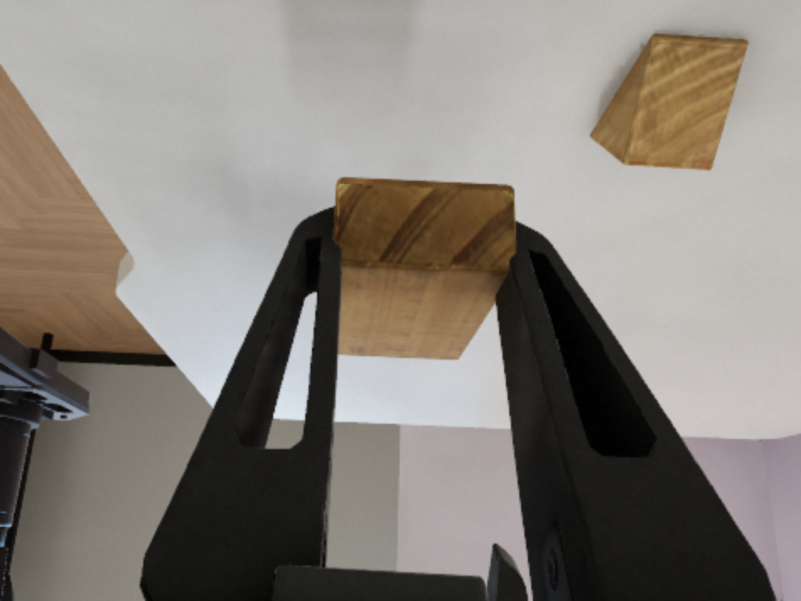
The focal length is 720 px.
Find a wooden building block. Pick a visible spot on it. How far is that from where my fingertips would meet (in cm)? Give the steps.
Where the fingertips would meet: pixel (419, 242), depth ≈ 12.5 cm
Wooden building block: pixel (678, 110), depth ≈ 18.8 cm
Forward = object depth − fingertip depth = 18.8 − 12.5 = 6.3 cm
Right of the fingertips ≈ 7.3 cm
Down from the fingertips ≈ -3.9 cm
Distance = √(forward² + right² + down²) = √(6.3² + 7.3² + (-3.9)²) = 10.4 cm
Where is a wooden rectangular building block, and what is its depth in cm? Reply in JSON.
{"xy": [417, 277], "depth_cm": 11.7}
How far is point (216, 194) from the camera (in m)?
0.28
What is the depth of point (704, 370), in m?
0.50
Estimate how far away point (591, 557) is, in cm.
7.0
